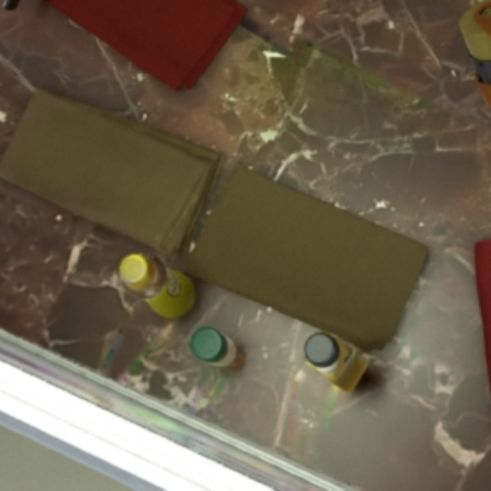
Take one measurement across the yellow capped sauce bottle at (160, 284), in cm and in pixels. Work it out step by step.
Physical size ≈ 4.5 cm
Endpoints: (148, 303), (170, 270)
Apparent size = √((170 - 148)² + (303 - 270)²) = 40 px
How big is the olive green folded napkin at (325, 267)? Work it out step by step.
Physical size ≈ 25.0 cm
Endpoints: (207, 216), (406, 302)
Apparent size = √((406 - 207)² + (302 - 216)²) = 217 px
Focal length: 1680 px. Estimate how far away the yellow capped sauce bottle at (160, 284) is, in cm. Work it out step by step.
Distance from the camera = focal length × physical size / apparent size = 1680 × 4.5 / 40 = 189.0 cm
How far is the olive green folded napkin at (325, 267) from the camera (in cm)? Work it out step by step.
Distance from the camera = focal length × physical size / apparent size = 1680 × 25.0 / 217 = 193.5 cm
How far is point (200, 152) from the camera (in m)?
1.96
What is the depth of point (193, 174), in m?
1.95
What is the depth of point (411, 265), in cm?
189.3
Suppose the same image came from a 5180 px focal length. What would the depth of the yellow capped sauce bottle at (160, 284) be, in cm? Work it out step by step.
Distance from the camera = focal length × physical size / apparent size = 5180 × 4.5 / 40 = 582.8 cm
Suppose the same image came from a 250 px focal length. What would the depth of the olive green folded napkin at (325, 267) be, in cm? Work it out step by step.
Distance from the camera = focal length × physical size / apparent size = 250 × 25.0 / 217 = 28.8 cm
